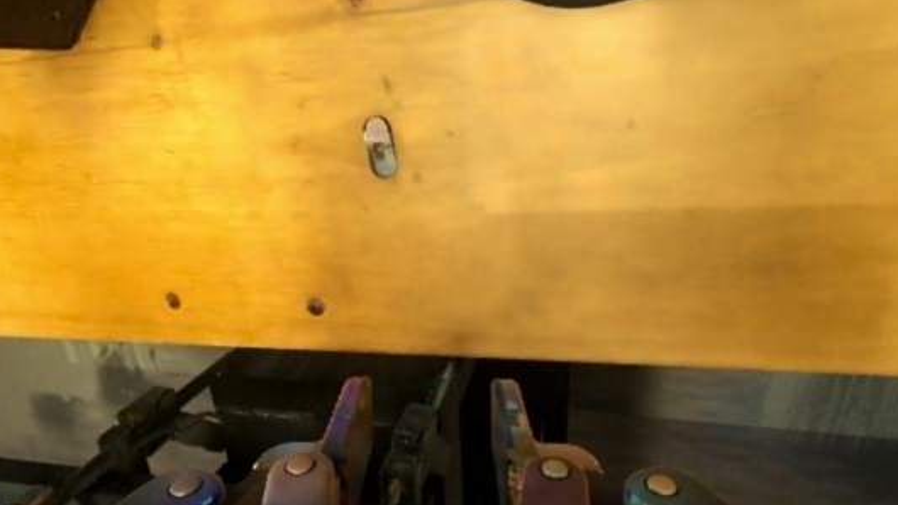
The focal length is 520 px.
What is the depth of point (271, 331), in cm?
26.0
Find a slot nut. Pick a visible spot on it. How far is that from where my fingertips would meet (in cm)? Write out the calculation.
Where the fingertips would meet: at (432, 410), depth ≈ 14.5 cm
Slot nut: at (382, 127), depth ≈ 20.5 cm
Forward = object depth - fingertip depth = 20.5 - 14.5 = 6.0 cm
Right of the fingertips ≈ -2.1 cm
Down from the fingertips ≈ -9.6 cm
Total distance = sqrt(forward^2 + right^2 + down^2) = sqrt(6.0^2 + (-2.1)^2 + (-9.6)^2) = 11.5 cm
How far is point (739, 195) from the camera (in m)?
0.186
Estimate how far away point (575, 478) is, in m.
0.095
